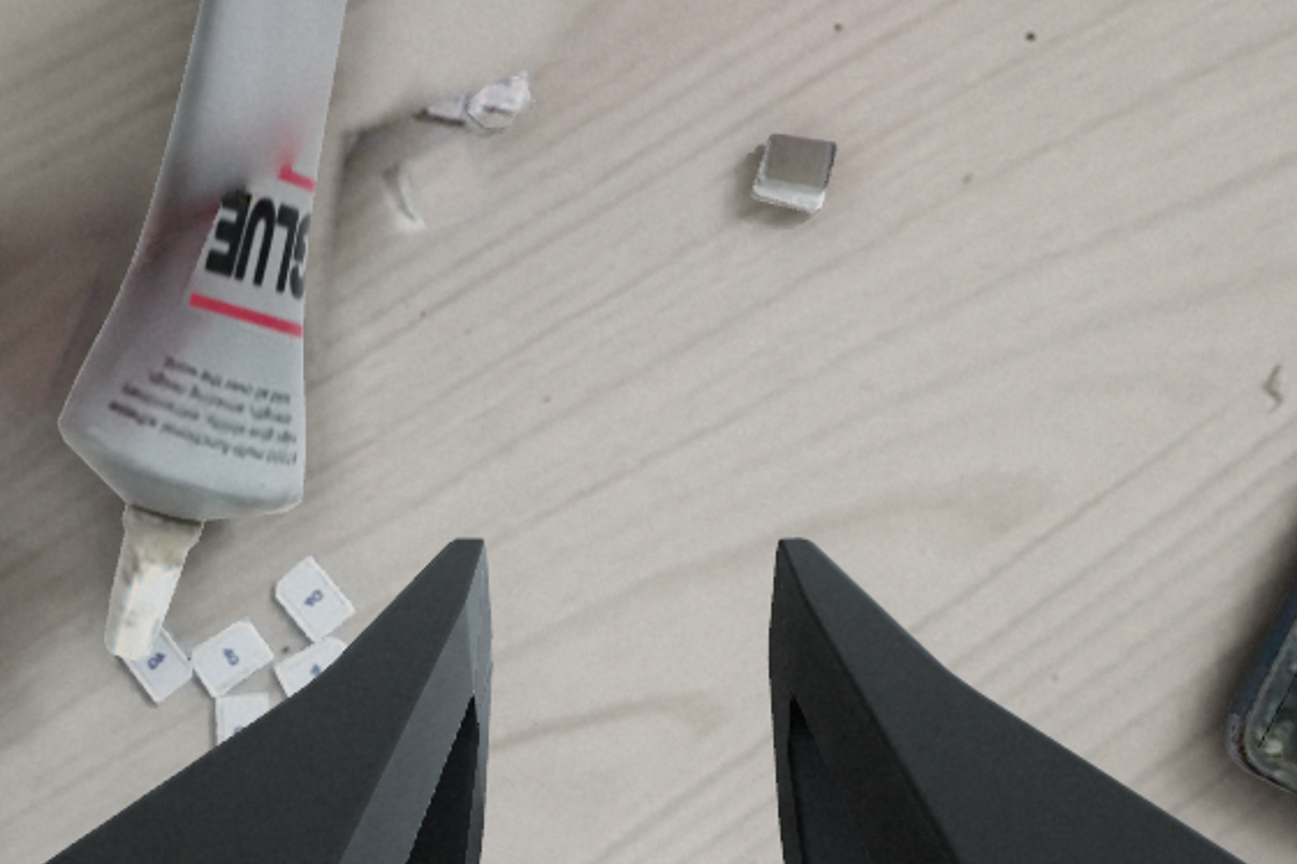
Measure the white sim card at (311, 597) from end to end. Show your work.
Real size ≈ 1.2 cm
Opposite edges: (289, 570), (336, 627)
Apparent size = √((336 − 289)² + (627 − 570)²) = 74 px
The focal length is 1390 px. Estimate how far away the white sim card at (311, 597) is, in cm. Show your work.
Depth = focal length × real size / apparent size = 1390 × 1.2 / 74 = 22.5 cm
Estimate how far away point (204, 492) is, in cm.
20.0
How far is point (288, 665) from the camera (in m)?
0.235
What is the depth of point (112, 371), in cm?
19.8
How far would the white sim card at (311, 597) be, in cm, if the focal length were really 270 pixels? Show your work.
Depth = focal length × real size / apparent size = 270 × 1.2 / 74 = 4.4 cm
